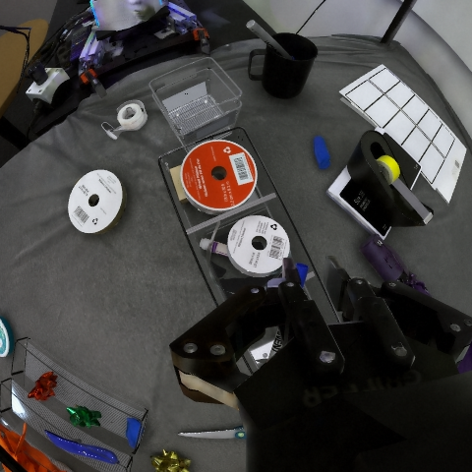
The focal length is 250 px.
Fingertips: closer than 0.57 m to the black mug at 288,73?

Yep

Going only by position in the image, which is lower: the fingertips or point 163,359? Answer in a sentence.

Point 163,359 is lower in the image.

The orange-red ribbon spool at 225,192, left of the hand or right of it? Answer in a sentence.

Relative to my fingers, the orange-red ribbon spool at 225,192 is on my left.

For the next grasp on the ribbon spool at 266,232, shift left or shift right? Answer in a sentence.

The lateral correction needed for the ribbon spool at 266,232 is to the left.

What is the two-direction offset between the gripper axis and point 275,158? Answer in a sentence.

To center point 275,158 on the tool axis, the gripper moves 0.010 m to the left and 0.078 m up.

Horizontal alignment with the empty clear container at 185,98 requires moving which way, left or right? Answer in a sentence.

Measured against the claw, the empty clear container at 185,98 lies left.

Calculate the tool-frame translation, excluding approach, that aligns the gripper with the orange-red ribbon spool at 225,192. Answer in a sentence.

In the end effector's frame, pointing the fingers straight at the orange-red ribbon spool at 225,192 calls for a shift of 0.078 m to the left and 0.035 m up.

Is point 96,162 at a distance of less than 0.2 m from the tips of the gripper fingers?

Nope

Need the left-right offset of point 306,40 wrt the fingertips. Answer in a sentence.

Measured left/right from the fingertips, point 306,40 sits 0.042 m to the right.

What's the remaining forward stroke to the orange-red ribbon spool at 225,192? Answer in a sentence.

For the fingertips to be even with the orange-red ribbon spool at 225,192, the arm must advance 0.152 m.

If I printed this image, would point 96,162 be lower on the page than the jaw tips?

Nope.

